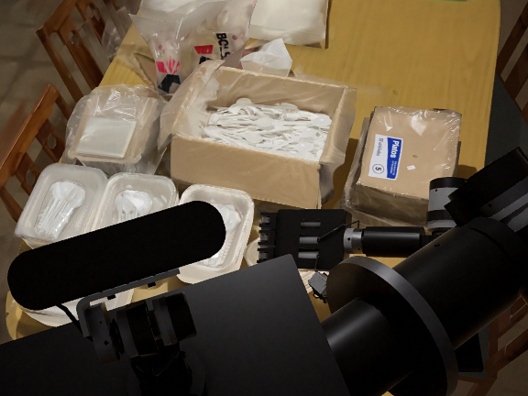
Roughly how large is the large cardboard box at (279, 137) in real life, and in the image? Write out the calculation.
Physical size ≈ 38.3 cm
Endpoints: (161, 113), (345, 151)
Size in the image = √((345 − 161)² + (151 − 113)²) = 188 px
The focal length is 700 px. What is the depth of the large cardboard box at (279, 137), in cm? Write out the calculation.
Distance = focal length × physical size ÷ size in the image = 700 × 38.3 ÷ 188 = 142.6 cm
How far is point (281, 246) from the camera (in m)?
1.178
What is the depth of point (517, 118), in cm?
187.0
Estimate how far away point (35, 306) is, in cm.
47.8
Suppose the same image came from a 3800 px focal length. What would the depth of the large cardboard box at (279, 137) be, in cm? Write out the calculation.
Distance = focal length × physical size ÷ size in the image = 3800 × 38.3 ÷ 188 = 774.1 cm
